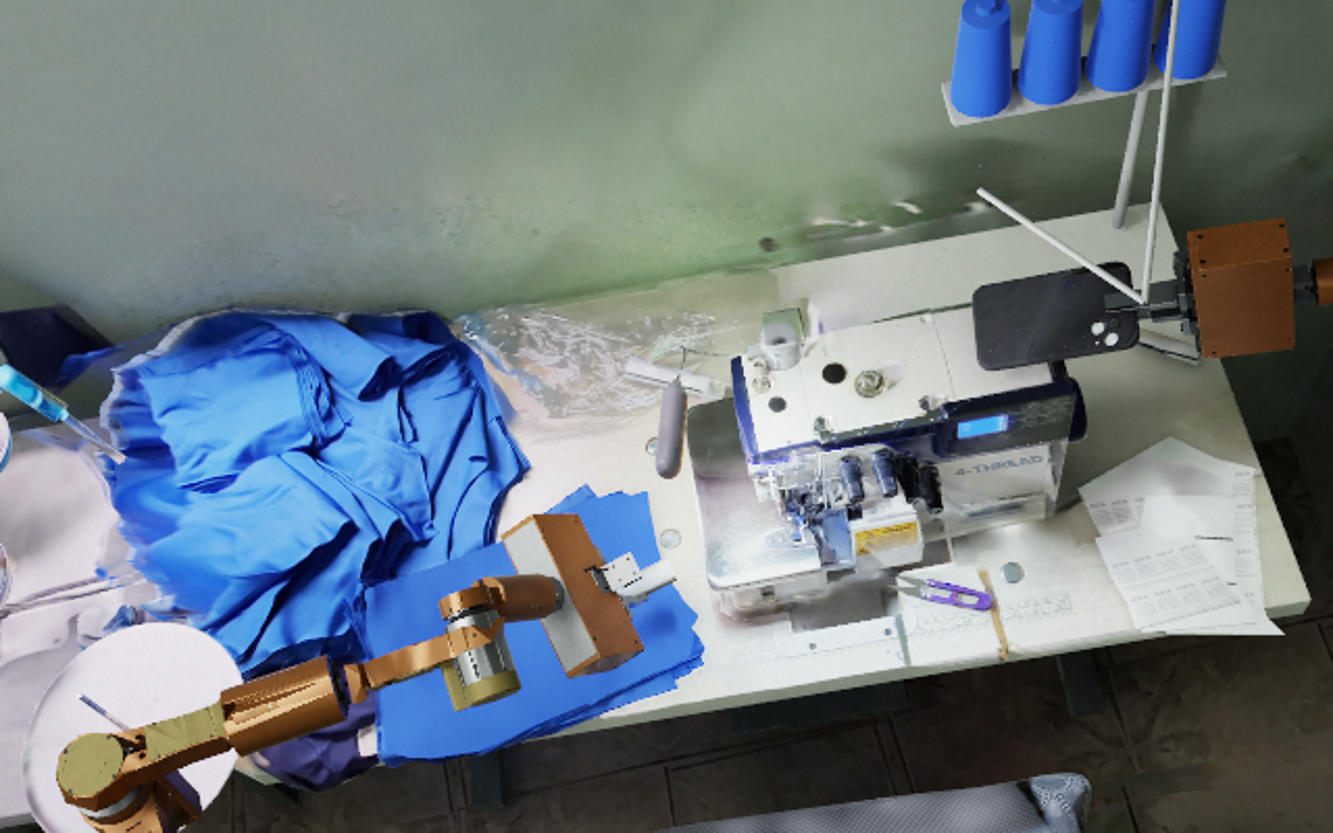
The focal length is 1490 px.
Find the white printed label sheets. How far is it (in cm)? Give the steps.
Location: (1173, 590)
Edges: (1155, 523), (1180, 618)
Size in pixels = sqrt((1180 - 1155)^2 + (618 - 523)^2) = 98 px
Actual size: about 10.9 cm
Depth = focal length * actual size / size in pixels = 1490 * 10.9 / 98 = 165.7 cm
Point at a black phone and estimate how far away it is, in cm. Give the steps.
Location: (1082, 319)
Edges: (974, 329), (1105, 308)
Size in pixels = sqrt((1105 - 974)^2 + (329 - 308)^2) = 133 px
Actual size: about 12.4 cm
Depth = focal length * actual size / size in pixels = 1490 * 12.4 / 133 = 138.9 cm
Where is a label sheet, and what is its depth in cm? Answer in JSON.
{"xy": [1204, 521], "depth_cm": 161.9}
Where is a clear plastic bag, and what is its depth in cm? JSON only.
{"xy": [534, 377], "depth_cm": 181.5}
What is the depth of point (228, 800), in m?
2.45
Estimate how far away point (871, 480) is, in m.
1.53
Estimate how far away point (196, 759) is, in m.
1.26
